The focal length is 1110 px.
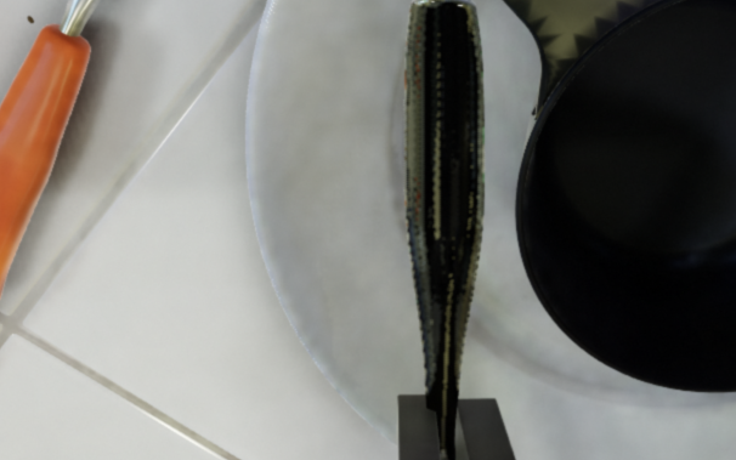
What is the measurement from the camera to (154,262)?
10.88 inches

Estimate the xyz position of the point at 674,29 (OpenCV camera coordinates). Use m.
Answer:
(0.068, -0.044, 0.244)

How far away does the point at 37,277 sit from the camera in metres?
0.277

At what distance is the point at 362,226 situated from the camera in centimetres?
25.3

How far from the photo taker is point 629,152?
0.257 metres

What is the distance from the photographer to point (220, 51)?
253mm

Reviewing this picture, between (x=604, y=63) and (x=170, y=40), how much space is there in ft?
0.322

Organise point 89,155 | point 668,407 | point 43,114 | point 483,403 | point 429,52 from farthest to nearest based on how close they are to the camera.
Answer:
point 668,407, point 89,155, point 43,114, point 483,403, point 429,52

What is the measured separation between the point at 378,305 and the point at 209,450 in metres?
0.075

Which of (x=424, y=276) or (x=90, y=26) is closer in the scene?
(x=424, y=276)

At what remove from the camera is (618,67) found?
24.7 centimetres

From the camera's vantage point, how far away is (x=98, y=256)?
0.902 feet

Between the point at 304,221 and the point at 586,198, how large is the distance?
0.068 metres

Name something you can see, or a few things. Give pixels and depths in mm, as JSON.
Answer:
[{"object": "metal spoon", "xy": [431, 211], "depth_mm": 178}]

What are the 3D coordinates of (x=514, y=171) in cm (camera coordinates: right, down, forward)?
(3.4, -1.4, 26.0)

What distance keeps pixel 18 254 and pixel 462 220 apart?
139mm

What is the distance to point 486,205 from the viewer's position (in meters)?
0.263

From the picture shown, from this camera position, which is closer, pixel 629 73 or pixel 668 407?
pixel 629 73
